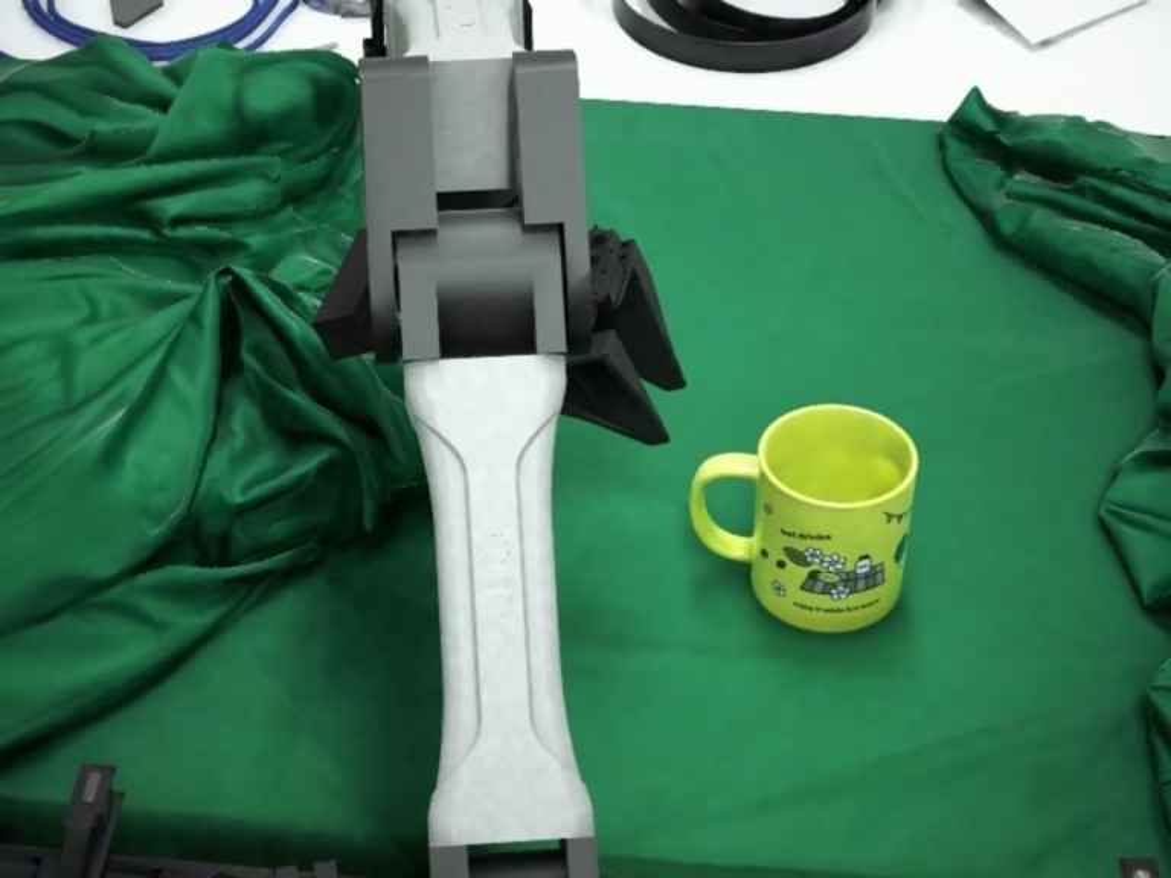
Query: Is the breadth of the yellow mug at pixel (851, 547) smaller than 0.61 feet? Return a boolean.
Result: true
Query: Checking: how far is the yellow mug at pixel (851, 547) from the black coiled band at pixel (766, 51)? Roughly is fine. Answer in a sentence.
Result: Taking depth into account, the yellow mug at pixel (851, 547) and the black coiled band at pixel (766, 51) are 2 feet apart.
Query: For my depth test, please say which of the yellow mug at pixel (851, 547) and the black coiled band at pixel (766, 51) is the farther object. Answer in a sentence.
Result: Comparing how far the yellow mug at pixel (851, 547) and the black coiled band at pixel (766, 51) are from the camera, the farther is the black coiled band.
